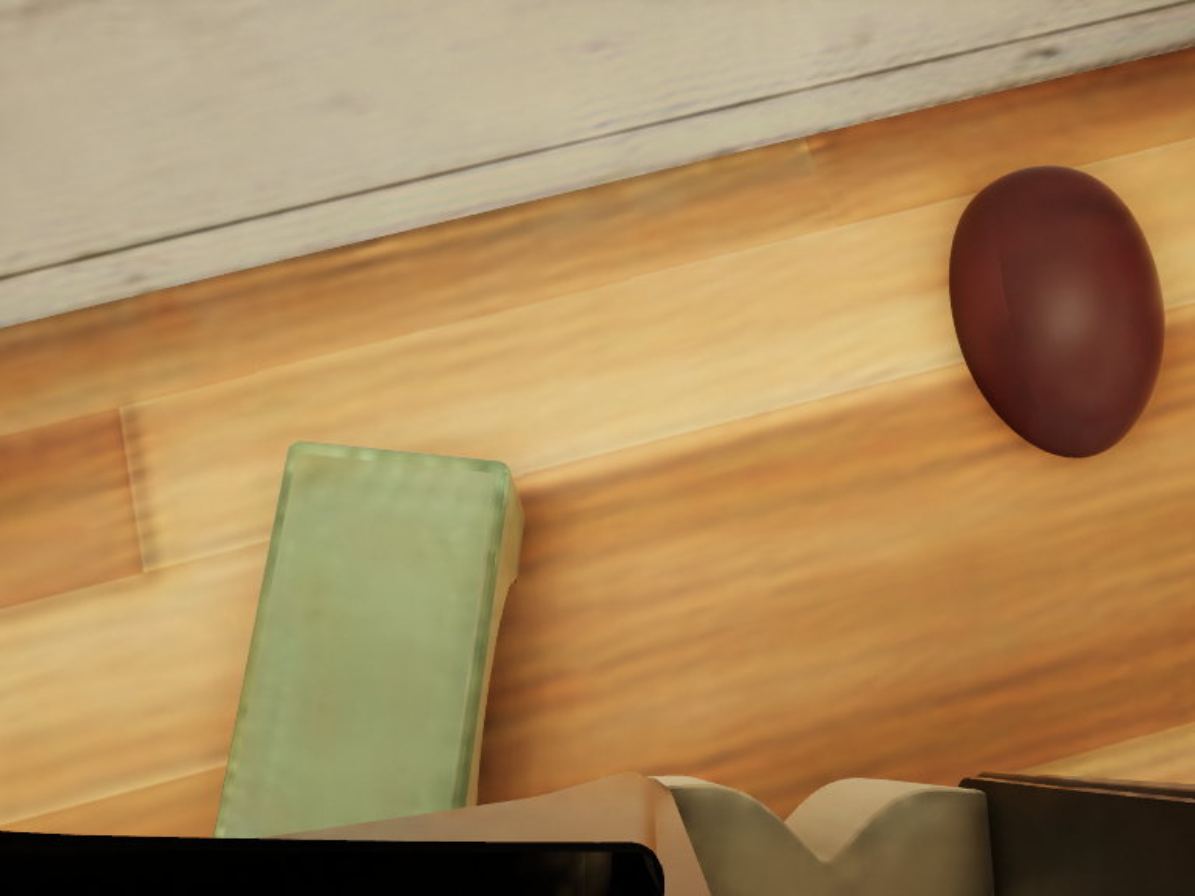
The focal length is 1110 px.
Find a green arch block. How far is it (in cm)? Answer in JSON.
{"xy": [424, 599], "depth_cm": 13.9}
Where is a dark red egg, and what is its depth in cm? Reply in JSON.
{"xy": [1068, 392], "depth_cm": 16.6}
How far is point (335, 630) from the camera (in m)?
0.138
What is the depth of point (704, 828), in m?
0.076
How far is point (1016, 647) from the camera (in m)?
0.166
